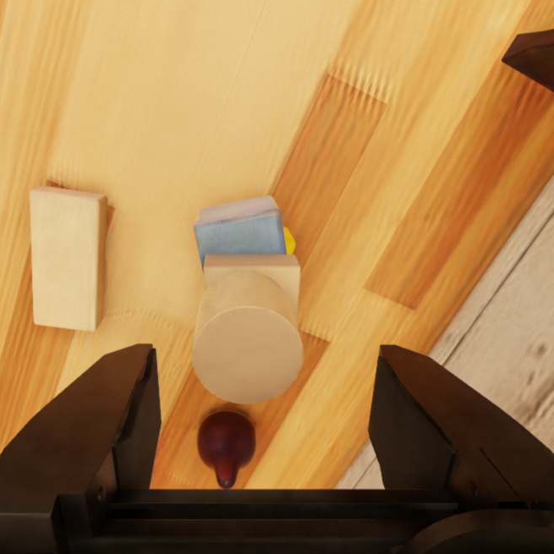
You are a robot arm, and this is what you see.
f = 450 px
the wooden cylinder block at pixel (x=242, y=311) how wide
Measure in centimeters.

2.7 centimetres.

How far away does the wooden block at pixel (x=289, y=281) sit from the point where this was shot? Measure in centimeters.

14.0 centimetres.

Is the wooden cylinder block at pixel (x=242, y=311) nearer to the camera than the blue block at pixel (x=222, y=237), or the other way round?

The wooden cylinder block.

